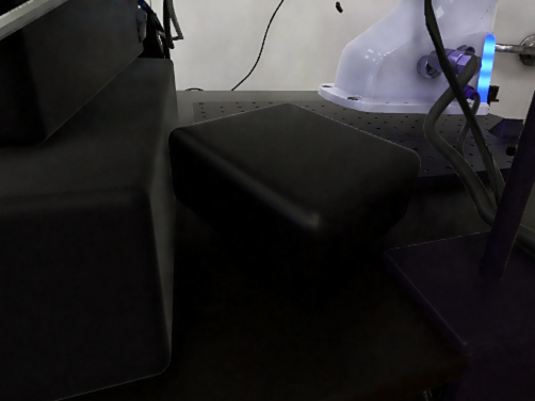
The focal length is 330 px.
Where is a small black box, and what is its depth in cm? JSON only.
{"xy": [309, 213], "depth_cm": 13.2}
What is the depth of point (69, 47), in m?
0.15
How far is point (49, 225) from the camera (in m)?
0.09
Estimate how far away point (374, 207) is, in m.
0.16
